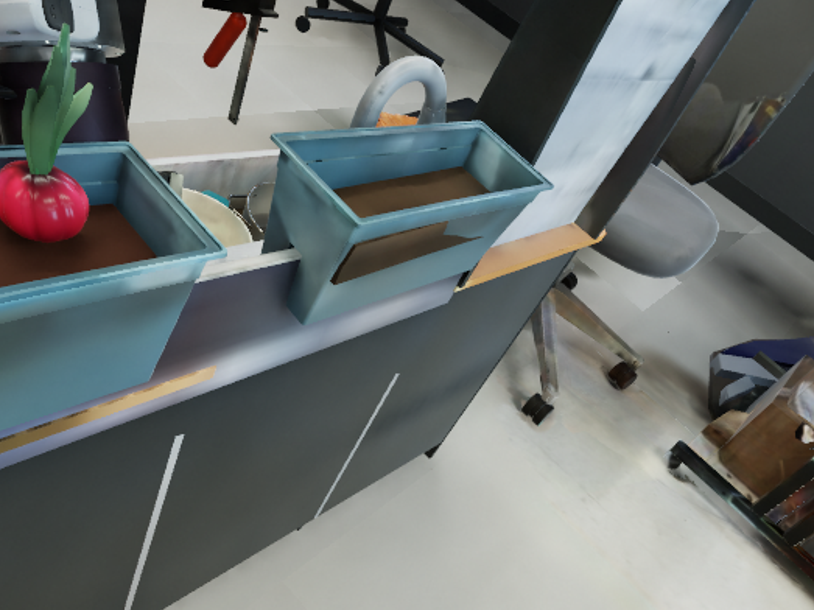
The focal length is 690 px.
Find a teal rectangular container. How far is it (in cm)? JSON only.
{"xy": [431, 217], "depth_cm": 53.5}
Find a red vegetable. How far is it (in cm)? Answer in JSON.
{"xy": [38, 213], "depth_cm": 34.7}
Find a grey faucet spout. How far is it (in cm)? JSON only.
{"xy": [374, 94], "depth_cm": 56.4}
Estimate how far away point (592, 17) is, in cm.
60.2
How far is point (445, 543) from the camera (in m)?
1.261
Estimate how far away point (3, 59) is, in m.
0.409
